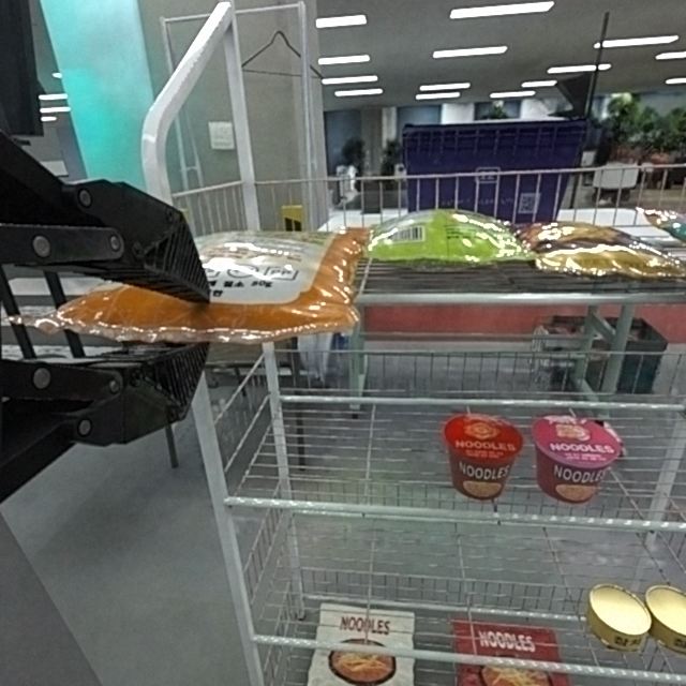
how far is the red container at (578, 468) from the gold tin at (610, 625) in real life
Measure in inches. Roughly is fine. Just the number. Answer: 12
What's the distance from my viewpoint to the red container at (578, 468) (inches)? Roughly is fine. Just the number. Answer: 19
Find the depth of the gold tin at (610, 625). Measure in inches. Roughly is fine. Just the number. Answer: 23
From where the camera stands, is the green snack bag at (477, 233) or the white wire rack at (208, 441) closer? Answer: green snack bag
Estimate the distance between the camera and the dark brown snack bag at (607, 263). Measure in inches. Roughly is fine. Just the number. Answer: 15
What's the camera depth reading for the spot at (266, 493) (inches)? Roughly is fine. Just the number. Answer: 54
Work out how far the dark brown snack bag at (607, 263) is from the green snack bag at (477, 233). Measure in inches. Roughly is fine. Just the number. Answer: 5
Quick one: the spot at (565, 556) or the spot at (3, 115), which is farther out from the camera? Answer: spot at (3, 115)
